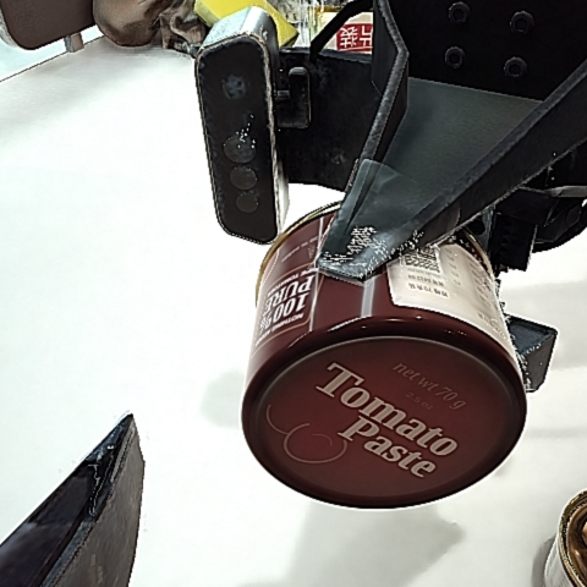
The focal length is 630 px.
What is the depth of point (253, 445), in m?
0.115
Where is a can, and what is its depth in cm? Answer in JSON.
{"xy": [338, 400], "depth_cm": 10.9}
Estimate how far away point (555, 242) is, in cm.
20.1
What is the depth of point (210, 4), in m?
0.725
